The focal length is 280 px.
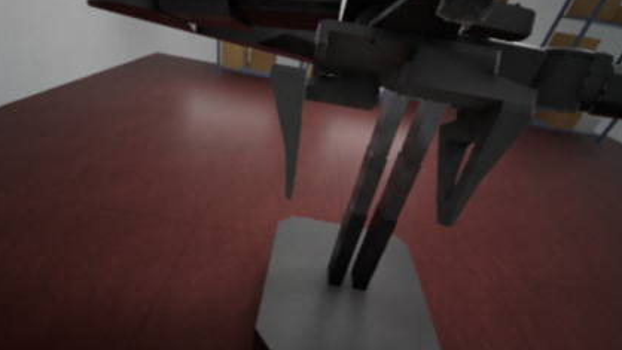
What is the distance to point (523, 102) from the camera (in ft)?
0.511

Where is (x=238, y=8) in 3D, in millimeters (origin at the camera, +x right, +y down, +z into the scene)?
(-69, -159, 267)

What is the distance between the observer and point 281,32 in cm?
39.1

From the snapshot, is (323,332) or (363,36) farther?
(323,332)

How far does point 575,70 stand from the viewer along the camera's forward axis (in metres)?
0.513

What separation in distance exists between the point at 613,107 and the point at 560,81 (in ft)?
0.302

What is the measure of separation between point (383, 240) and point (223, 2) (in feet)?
2.719

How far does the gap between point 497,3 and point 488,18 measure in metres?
0.024

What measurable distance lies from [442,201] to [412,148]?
0.591m

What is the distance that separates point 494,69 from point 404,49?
0.161ft

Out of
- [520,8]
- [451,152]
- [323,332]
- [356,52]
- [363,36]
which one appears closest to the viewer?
[363,36]

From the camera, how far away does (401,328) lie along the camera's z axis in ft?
3.188

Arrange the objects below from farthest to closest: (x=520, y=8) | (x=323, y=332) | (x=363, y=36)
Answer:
(x=323, y=332) > (x=520, y=8) > (x=363, y=36)

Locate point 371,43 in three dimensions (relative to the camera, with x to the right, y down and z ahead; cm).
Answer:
(3.4, -7.4, 16.0)

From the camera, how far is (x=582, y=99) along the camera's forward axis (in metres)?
0.525

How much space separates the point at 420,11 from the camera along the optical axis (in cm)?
13.4

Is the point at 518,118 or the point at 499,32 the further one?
the point at 499,32

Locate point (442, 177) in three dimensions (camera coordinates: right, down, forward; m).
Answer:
(0.091, 0.002, 0.199)

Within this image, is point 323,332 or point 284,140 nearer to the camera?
point 284,140

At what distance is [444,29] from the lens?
0.145 metres

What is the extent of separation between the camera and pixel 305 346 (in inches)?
34.04

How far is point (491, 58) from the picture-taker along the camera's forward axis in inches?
6.09
